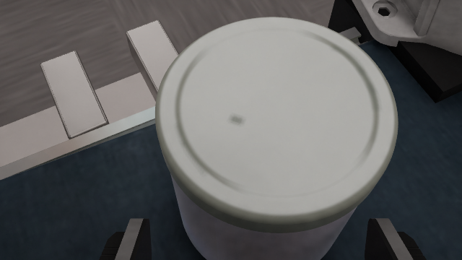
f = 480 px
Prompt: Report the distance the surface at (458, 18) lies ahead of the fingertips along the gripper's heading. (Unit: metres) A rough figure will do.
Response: The surface at (458, 18) lies ahead of the gripper tips, along the gripper axis, by 0.13 metres.

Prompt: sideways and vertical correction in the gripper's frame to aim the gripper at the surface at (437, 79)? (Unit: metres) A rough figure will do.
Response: To line the gripper up with the surface at (437, 79) in its own frame, it should move 0.12 metres to the right and 0.03 metres up.

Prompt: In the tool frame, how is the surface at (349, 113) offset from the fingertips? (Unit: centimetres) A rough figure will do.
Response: The hand-frame displacement from the fingertips to the surface at (349, 113) is 3 centimetres to the right, 5 centimetres up and 1 centimetre forward.

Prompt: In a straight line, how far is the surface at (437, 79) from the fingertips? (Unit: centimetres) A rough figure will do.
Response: The surface at (437, 79) sits 18 centimetres from the gripper's fingertips.

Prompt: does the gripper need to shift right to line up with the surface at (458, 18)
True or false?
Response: True

